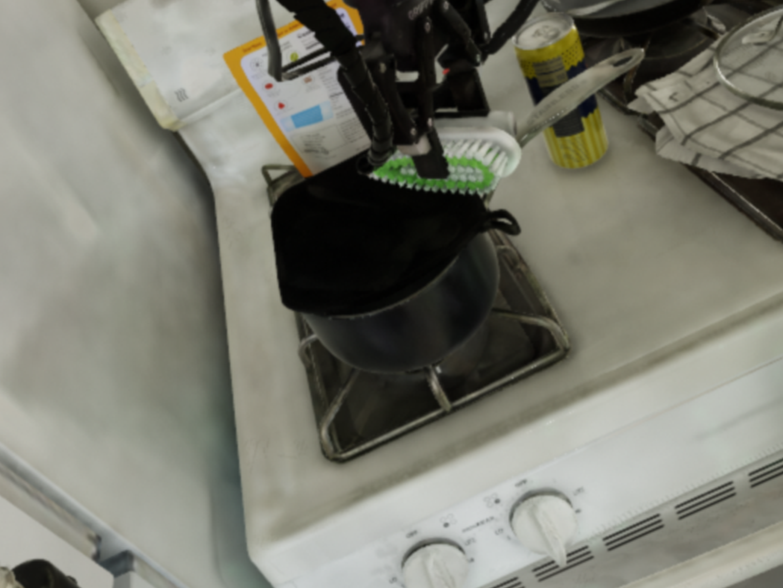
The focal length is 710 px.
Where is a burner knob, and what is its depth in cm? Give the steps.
Pixel: (549, 532)
Edges: (513, 503), (576, 537)
Span in the image = sqrt((576 - 513)^2 + (537 - 503)^2) = 72 px
Real span ≈ 5.5 cm
Depth = focal length * real span / span in the image = 710 * 5.5 / 72 = 54.2 cm
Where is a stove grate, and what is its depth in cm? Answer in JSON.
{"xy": [558, 329], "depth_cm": 54.1}
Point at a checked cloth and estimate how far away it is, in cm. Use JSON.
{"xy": [711, 109], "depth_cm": 58.9}
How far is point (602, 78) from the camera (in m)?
0.544
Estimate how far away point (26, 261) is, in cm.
50.4
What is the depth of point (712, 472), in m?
0.541
